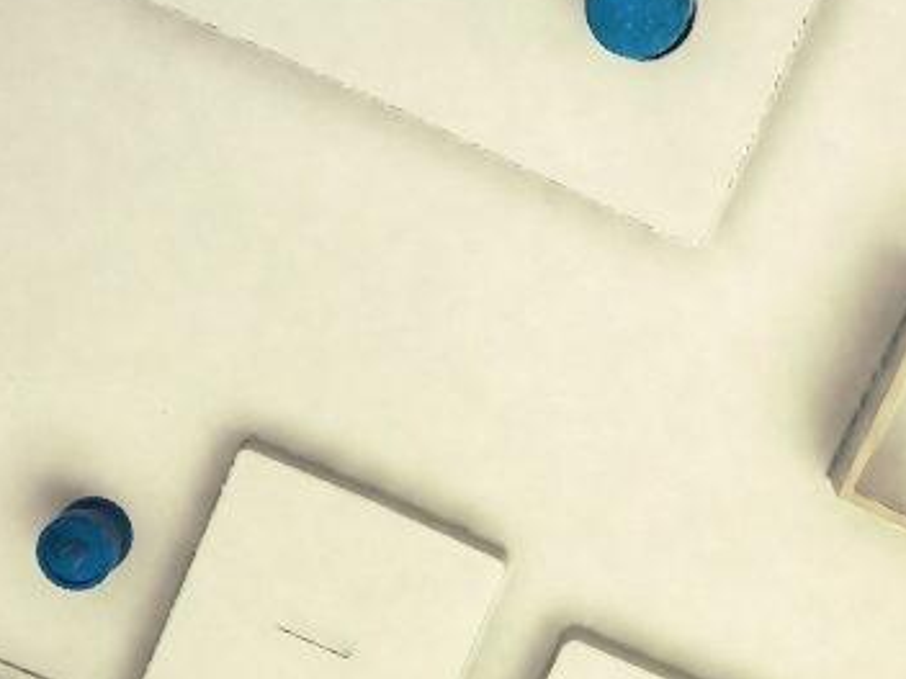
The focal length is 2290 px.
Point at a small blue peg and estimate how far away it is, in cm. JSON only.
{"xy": [73, 549], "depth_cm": 39.2}
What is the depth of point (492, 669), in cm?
41.2
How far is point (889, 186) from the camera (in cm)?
39.2
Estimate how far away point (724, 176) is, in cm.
37.9
